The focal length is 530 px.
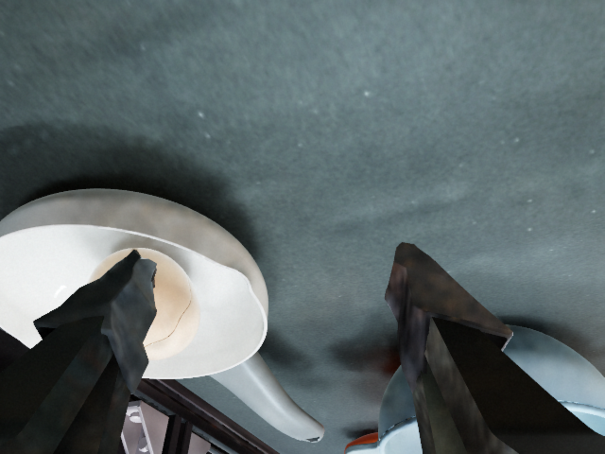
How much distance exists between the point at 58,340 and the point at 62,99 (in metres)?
0.107

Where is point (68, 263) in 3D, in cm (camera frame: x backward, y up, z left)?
(-23.9, -1.6, 10.6)

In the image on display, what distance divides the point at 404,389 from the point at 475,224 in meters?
0.092

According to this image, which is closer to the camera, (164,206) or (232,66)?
(232,66)

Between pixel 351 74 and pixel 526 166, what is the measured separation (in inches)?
2.91

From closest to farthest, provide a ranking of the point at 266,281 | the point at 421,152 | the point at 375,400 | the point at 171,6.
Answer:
the point at 171,6 < the point at 421,152 < the point at 266,281 < the point at 375,400

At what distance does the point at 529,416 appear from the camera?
0.249 feet

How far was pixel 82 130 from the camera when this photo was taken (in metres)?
0.183

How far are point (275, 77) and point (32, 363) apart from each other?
0.109 m

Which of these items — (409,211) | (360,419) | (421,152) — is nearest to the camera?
(421,152)

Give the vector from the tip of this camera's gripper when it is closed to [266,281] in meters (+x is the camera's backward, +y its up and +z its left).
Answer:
(-0.120, -0.016, 0.010)

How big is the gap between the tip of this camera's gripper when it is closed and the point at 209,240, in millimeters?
66

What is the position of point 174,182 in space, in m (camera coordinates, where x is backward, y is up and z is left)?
(-0.201, 0.017, 0.049)

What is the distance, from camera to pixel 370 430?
391 millimetres

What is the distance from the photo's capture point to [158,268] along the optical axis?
0.680ft

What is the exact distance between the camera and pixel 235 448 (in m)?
0.384

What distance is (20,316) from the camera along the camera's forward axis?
23.7 centimetres

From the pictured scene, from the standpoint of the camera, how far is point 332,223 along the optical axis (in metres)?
0.215

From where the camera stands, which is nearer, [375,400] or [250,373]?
[250,373]

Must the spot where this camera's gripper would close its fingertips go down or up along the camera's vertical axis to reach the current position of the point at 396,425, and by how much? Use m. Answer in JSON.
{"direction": "down", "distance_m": 0.083}

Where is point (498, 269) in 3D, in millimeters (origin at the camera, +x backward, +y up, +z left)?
(-234, -19, -87)

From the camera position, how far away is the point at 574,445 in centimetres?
6.8

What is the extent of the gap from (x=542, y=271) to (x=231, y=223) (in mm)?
138

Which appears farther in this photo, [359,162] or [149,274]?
[359,162]

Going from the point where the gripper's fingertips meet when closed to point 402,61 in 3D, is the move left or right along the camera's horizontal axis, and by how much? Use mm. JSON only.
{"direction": "right", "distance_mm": 37}

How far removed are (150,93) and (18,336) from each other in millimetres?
136

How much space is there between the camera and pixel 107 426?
0.104 meters
